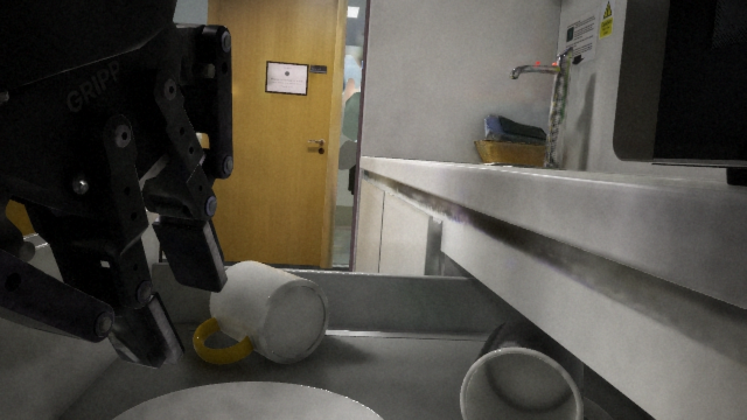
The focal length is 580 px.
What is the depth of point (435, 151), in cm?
177.4
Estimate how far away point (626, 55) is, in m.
0.366
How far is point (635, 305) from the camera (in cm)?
28.3
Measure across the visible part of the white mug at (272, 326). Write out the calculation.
True size ~ 11.8 cm
Edge pixels: (210, 303), (319, 343)
Size in the image = sqrt((319 - 210)**2 + (343 - 303)**2) = 116 px
